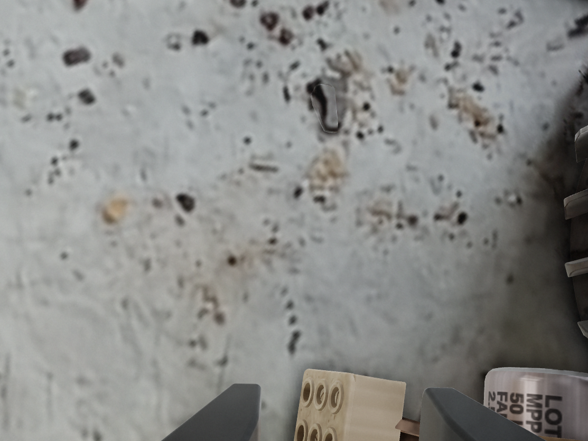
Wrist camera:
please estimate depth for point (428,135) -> 7.5in.
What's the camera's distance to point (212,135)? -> 6.9in.
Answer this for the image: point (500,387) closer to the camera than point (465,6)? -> Yes.
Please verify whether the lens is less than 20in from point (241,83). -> Yes.
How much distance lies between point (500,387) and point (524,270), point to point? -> 1.5in.
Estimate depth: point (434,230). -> 7.3in.
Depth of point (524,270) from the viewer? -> 7.5in.
